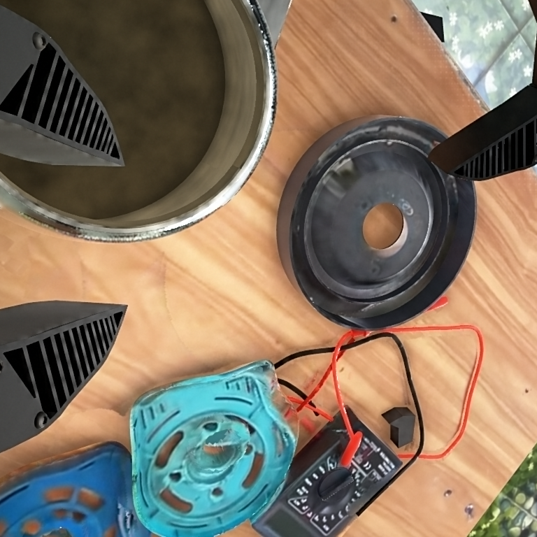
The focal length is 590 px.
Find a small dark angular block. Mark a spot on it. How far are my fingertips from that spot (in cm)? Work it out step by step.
Where the fingertips would meet: at (87, 234), depth ~ 17.8 cm
Small dark angular block: at (403, 433), depth ~ 50.3 cm
Forward = object depth - fingertip depth = 50.3 - 17.8 = 32.5 cm
Right of the fingertips ~ 12.7 cm
Down from the fingertips ~ 15.0 cm
Straight-line distance = sqrt(forward**2 + right**2 + down**2) = sqrt(32.5**2 + 12.7**2 + 15.0**2) = 38.0 cm
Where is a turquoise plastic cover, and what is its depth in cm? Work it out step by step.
Position in the image: (228, 475)
Edge pixels: (132, 474), (298, 432)
Span in the image = sqrt((298 - 132)**2 + (474 - 432)**2) = 171 px
Real span ~ 11.7 cm
Depth = focal length * real span / span in the image = 590 * 11.7 / 171 = 40.4 cm
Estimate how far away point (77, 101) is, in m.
0.149
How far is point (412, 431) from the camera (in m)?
0.507
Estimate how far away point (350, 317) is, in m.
0.449
